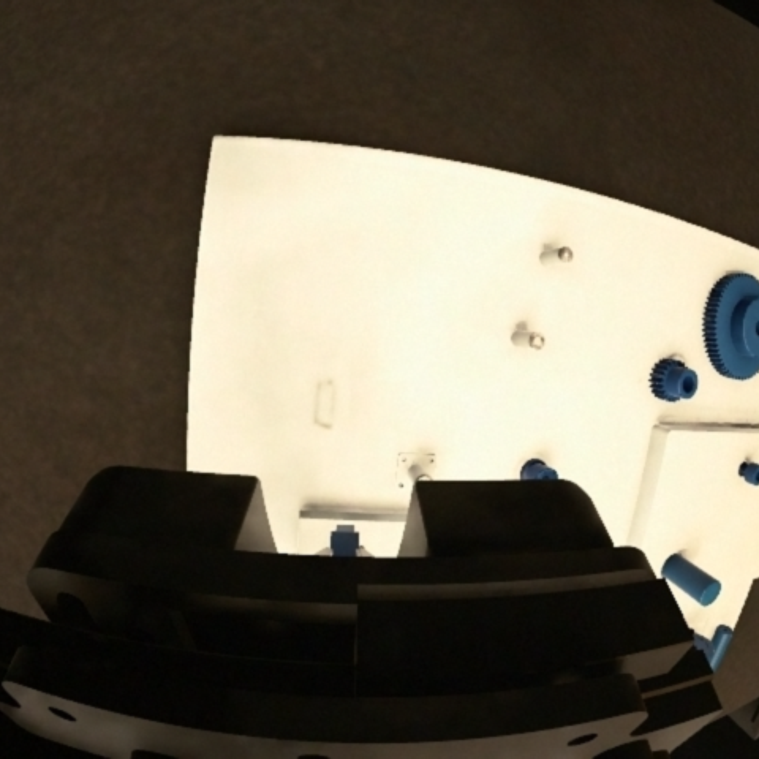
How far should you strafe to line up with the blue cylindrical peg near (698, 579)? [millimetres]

Right: 185 millimeters

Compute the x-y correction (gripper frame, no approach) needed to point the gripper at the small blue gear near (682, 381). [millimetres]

Right: 164 millimeters, up: 26 millimeters

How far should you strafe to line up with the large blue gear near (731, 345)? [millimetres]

Right: 213 millimeters

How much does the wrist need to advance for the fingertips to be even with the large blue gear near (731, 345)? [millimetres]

96 millimeters

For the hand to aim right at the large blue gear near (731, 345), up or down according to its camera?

Up

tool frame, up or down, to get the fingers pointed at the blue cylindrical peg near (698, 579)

Down

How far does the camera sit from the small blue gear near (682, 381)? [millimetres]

205 millimeters

